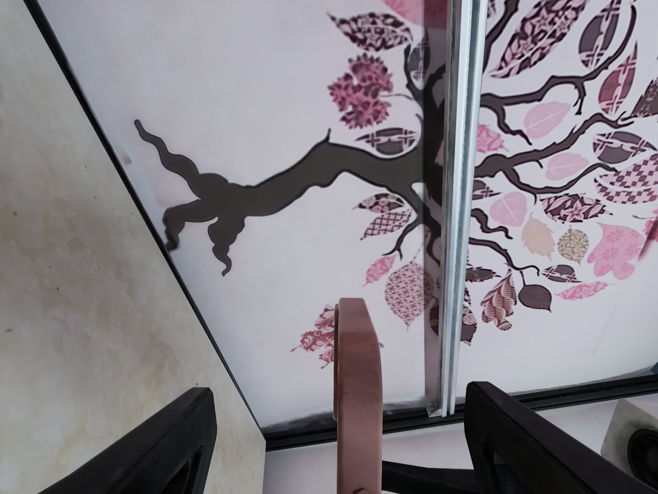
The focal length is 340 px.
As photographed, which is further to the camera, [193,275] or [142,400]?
[193,275]

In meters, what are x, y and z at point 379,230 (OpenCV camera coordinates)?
(0.081, -0.027, 0.553)

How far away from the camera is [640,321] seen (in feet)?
2.274

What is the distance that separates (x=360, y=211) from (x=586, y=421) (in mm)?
738

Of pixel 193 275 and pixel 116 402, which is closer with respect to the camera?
pixel 116 402

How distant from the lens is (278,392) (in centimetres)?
77.9

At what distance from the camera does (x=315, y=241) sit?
0.557m

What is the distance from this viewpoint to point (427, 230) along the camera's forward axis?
55.7 centimetres

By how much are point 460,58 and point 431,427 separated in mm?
780

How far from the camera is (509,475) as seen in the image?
2.82 inches

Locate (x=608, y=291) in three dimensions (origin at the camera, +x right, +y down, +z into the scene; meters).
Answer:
(0.516, 0.082, 0.636)

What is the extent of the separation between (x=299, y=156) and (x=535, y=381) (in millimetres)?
752

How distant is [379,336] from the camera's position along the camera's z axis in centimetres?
70.3

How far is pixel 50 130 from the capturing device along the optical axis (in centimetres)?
30.9

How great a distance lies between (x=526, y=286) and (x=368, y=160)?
15.28 inches

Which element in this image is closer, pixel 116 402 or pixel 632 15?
pixel 116 402

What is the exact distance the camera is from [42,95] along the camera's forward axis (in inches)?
12.12
